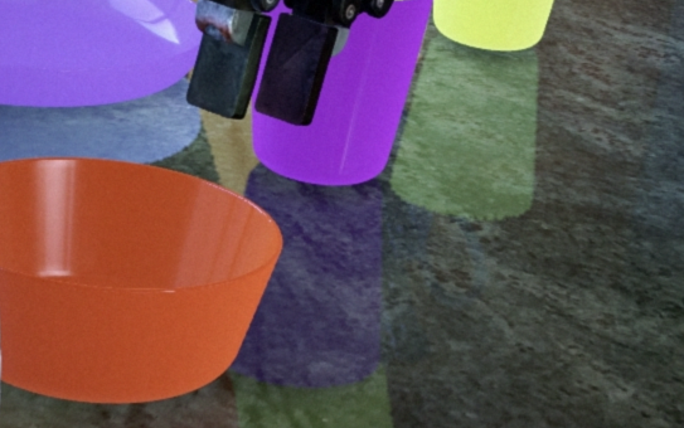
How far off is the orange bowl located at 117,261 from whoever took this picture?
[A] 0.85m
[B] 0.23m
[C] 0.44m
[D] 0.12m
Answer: [A] 0.85m
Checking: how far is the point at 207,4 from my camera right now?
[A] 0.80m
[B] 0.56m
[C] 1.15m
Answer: [A] 0.80m
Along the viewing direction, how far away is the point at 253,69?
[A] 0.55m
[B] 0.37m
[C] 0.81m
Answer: [C] 0.81m
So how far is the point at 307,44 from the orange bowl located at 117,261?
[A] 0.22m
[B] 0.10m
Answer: [B] 0.10m
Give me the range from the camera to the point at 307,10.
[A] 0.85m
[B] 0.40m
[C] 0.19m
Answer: [A] 0.85m
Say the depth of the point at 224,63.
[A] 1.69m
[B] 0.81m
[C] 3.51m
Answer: [B] 0.81m
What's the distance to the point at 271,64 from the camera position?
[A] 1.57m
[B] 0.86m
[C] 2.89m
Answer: [B] 0.86m
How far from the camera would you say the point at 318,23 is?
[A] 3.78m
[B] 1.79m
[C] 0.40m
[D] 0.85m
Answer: [D] 0.85m
